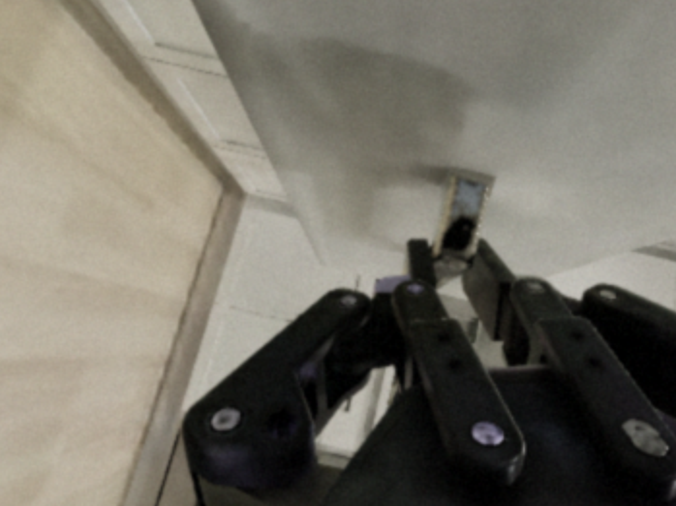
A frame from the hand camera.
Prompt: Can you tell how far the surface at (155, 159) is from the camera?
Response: about 4.8 feet

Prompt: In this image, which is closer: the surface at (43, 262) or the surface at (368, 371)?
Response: the surface at (368, 371)

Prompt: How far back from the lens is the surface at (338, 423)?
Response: about 5.9 feet

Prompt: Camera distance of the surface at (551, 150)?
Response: about 0.4 feet

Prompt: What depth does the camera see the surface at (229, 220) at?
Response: about 6.9 feet

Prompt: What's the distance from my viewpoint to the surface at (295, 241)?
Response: about 6.4 feet

